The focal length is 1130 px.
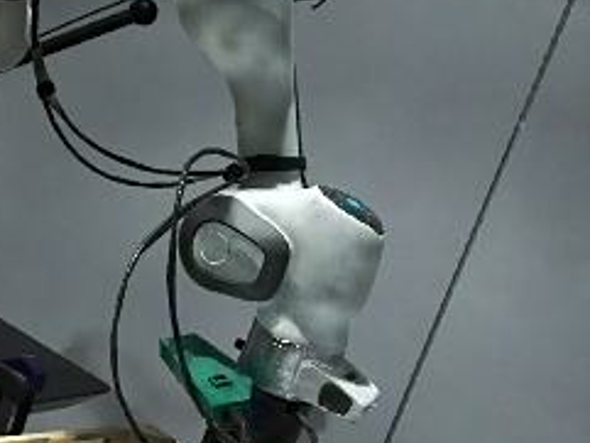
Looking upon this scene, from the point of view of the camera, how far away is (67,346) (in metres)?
2.317

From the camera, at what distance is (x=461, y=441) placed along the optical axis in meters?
1.907

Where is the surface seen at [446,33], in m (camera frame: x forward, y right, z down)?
(1.940, 0.259, -0.320)

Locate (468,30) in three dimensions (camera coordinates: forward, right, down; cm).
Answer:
(192.1, 29.3, -32.1)

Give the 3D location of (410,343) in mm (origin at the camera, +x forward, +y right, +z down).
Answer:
(1957, 201, 214)

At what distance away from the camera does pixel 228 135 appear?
2.142 metres

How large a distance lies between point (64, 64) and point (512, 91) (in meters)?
0.951

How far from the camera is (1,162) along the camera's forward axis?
240.9 centimetres

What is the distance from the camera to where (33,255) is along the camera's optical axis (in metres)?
2.364

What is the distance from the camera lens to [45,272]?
92.43 inches

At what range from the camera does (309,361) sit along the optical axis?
98.6 centimetres

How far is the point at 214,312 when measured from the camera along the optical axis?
2.150m

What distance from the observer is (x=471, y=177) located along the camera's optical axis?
1912 mm
